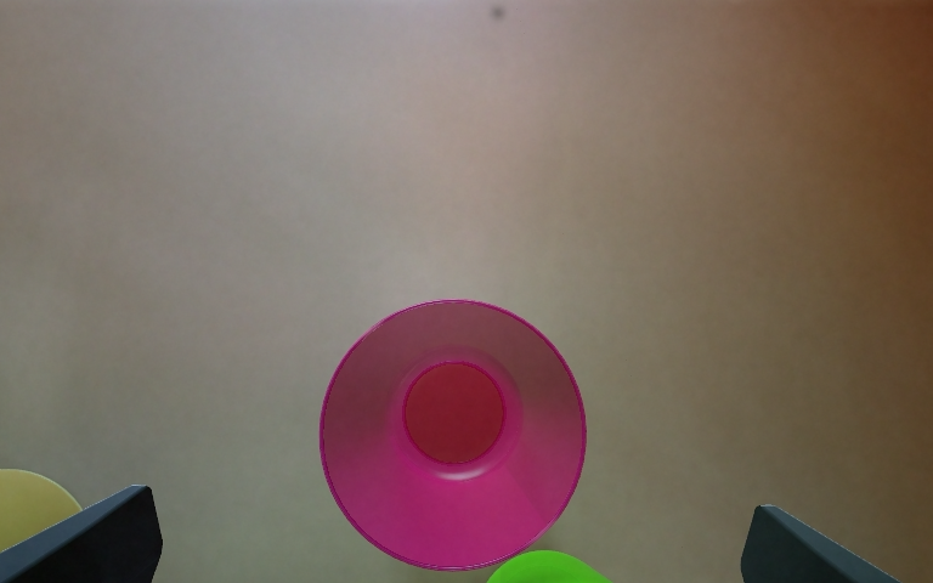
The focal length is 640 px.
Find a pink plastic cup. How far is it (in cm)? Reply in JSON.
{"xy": [419, 474], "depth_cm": 25.9}
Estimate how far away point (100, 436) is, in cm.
26.5
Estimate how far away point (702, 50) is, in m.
0.29
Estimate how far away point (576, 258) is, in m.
0.28
